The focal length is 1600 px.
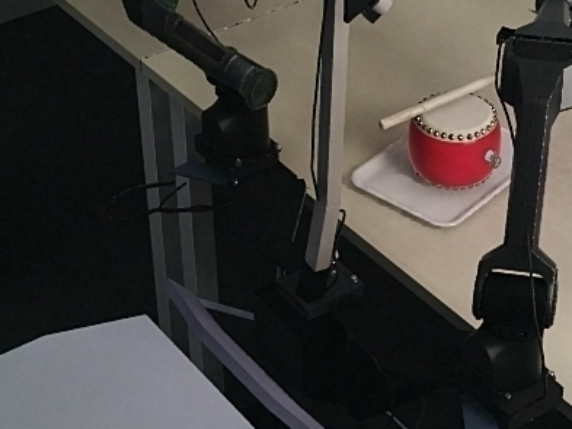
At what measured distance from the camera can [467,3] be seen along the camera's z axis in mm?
2795

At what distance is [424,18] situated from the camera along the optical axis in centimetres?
275.9

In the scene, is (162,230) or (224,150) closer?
(224,150)

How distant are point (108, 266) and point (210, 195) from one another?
0.68 metres

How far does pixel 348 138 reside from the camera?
247.2 centimetres

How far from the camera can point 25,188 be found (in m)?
3.66

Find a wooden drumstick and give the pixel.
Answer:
[430, 103]

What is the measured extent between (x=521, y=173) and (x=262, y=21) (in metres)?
0.99

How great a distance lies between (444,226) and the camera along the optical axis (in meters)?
2.27

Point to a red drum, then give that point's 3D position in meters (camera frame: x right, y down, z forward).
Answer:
(454, 144), at (0.242, -0.100, 2.290)

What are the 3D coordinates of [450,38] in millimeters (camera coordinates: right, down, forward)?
(279, -299, 2703)

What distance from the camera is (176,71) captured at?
2.64m

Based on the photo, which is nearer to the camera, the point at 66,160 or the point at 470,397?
the point at 470,397

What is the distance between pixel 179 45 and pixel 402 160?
0.43 metres

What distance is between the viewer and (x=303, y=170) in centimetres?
240.8

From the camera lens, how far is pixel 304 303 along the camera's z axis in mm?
2125

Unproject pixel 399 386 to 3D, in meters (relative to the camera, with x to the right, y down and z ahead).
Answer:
(0.220, 0.333, 3.114)

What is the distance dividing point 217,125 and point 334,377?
40.3cm

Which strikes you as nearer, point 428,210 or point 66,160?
point 428,210
